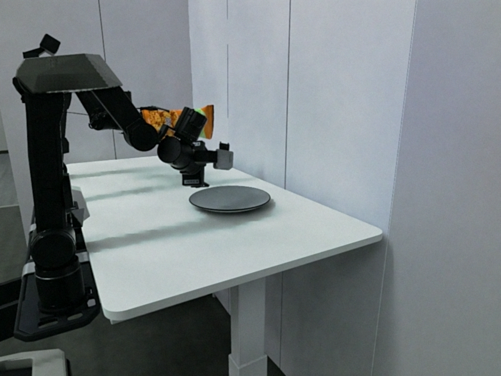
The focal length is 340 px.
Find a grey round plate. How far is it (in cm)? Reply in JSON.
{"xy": [224, 196], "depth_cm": 100.2}
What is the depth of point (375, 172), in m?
0.793
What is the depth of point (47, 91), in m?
0.561
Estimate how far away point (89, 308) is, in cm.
67.8
